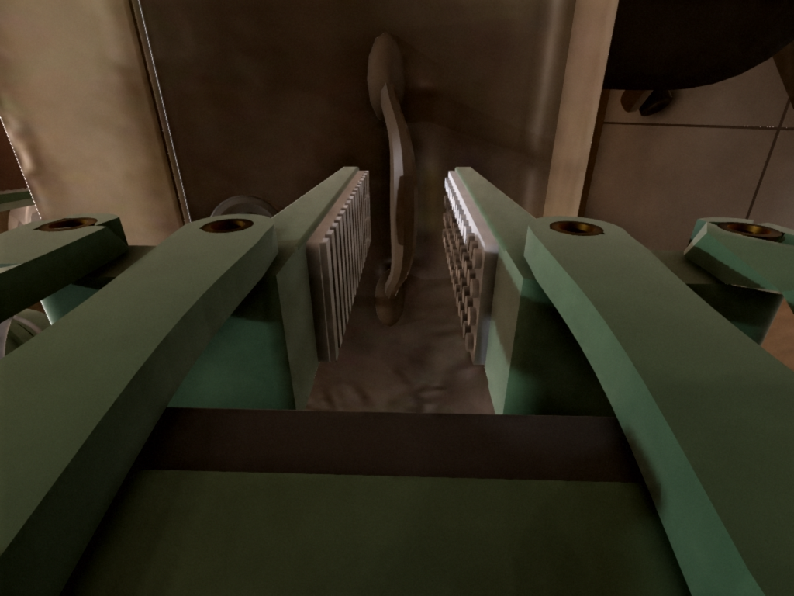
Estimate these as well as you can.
**What is the distance that the fingertips are from point x=460, y=40?**
Approximately 2.6 in.

**Estimate depth: point x=239, y=98.**
Maybe 4.8 in.

**How much do the fingers need to go left or right to get in line with point x=593, y=120?**
3.1 in to the right.

**How much more must the gripper move forward for its fingers to be level with point x=593, y=120?**
I'd say 2.7 in.

**Determine the lateral and vertical displacement of the end effector required to align it with point x=239, y=98 in the tool frame.**
Shift it 2.0 in to the left and 1.2 in up.

